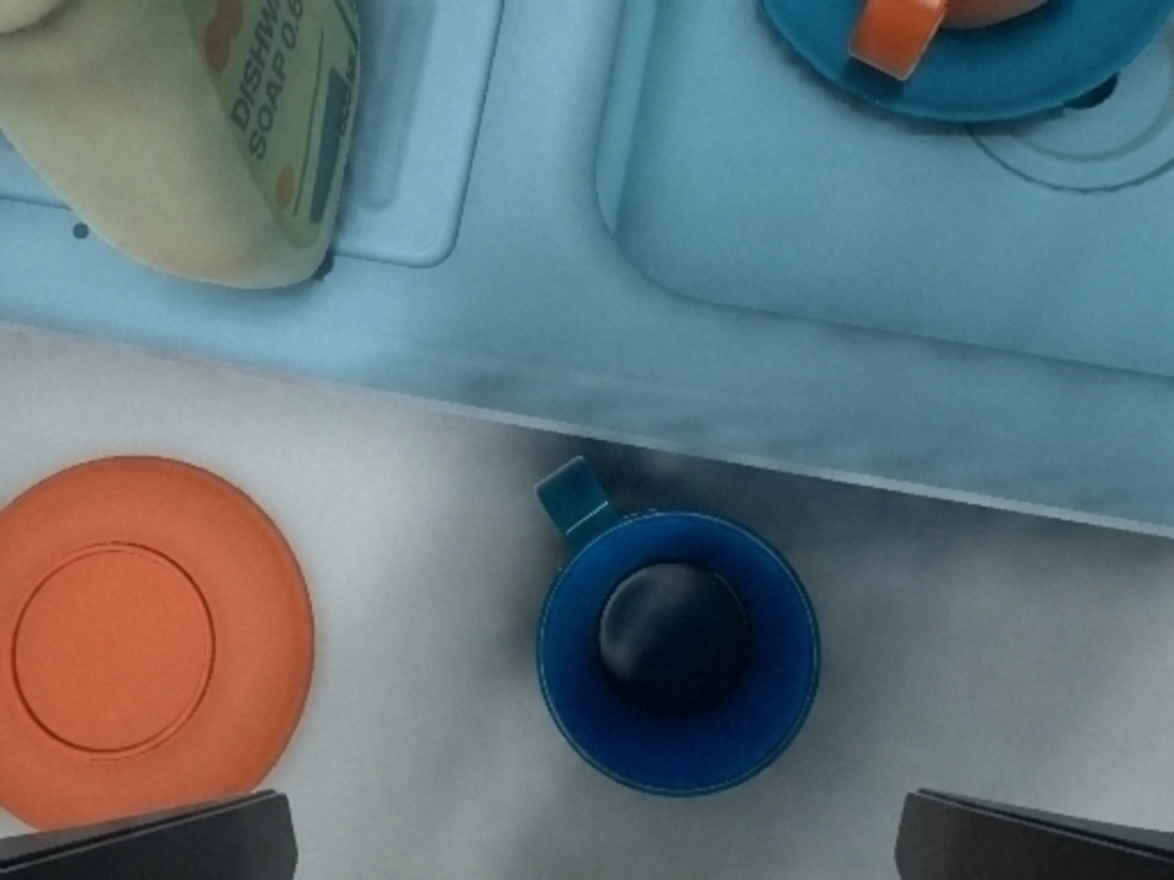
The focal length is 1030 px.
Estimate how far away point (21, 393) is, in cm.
27.1
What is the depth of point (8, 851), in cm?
7.3
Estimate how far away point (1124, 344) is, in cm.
21.7
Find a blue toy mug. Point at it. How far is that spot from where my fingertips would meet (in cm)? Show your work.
Where the fingertips would meet: at (596, 821), depth ≈ 12.6 cm
Blue toy mug: at (627, 629), depth ≈ 25.1 cm
Forward = object depth − fingertip depth = 25.1 − 12.6 = 12.5 cm
Right of the fingertips ≈ 0.9 cm
Down from the fingertips ≈ -0.1 cm
Distance = √(forward² + right² + down²) = √(12.5² + 0.9² + (-0.1)²) = 12.5 cm
